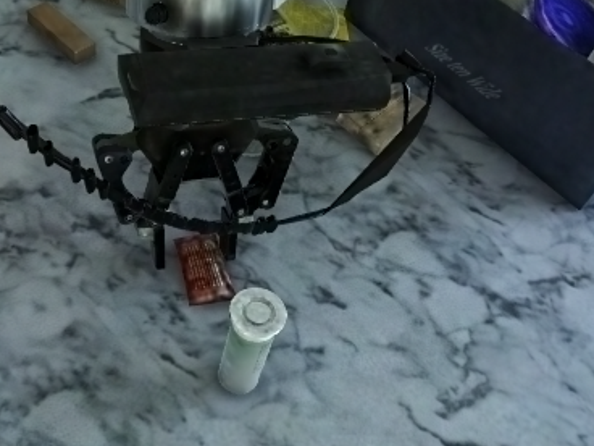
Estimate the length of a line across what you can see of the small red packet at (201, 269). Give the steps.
Real span: about 3.2 cm
Endpoints: (182, 274), (224, 264)
Apparent span = sqrt((224 - 182)^2 + (274 - 264)^2) = 43 px
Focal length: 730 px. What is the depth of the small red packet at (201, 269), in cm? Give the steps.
Distance from the camera = focal length * real span / apparent span = 730 * 3.2 / 43 = 54.3 cm
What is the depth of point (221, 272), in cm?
54.9
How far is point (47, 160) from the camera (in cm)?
33.3
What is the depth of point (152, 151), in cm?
48.0
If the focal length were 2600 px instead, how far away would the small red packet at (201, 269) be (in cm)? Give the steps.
Distance from the camera = focal length * real span / apparent span = 2600 * 3.2 / 43 = 193.5 cm
